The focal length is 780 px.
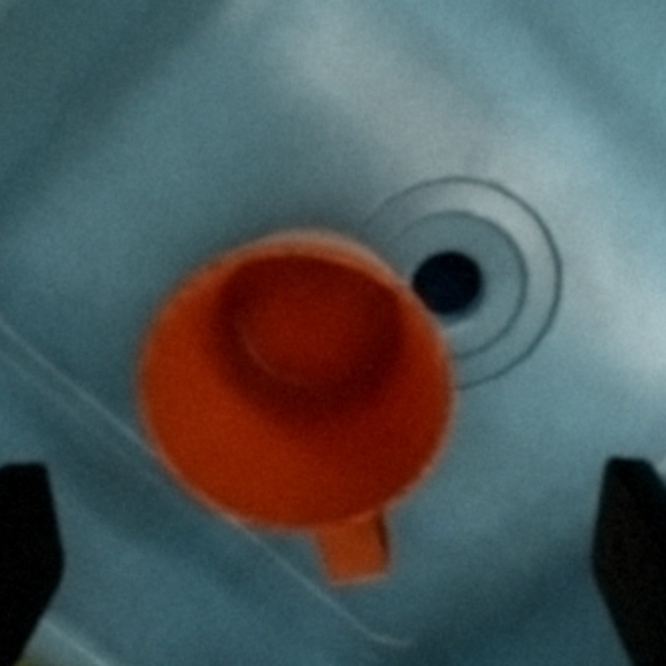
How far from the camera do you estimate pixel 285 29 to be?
159 millimetres

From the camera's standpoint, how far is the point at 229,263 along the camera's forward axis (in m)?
0.13

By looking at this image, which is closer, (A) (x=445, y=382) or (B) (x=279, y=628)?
(A) (x=445, y=382)

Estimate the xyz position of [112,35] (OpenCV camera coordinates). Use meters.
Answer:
(-0.040, -0.053, 0.147)

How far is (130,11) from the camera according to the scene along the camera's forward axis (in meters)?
0.14

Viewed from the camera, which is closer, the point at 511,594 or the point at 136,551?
the point at 136,551

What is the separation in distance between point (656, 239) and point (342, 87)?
74mm

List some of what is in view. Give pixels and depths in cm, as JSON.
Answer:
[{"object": "orange cup", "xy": [239, 378], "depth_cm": 17.7}]

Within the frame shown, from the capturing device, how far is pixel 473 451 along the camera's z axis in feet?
0.62

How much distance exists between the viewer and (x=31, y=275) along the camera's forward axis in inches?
7.02

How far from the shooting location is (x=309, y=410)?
0.18m

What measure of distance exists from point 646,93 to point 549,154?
0.071 ft

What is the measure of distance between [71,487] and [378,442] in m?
0.07

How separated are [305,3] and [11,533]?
11.1 centimetres

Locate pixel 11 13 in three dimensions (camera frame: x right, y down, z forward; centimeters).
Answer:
(-4.5, -4.5, 11.6)

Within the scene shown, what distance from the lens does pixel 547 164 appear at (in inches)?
6.52

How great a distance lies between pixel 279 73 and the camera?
0.16 metres

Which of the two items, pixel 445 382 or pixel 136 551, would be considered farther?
pixel 136 551
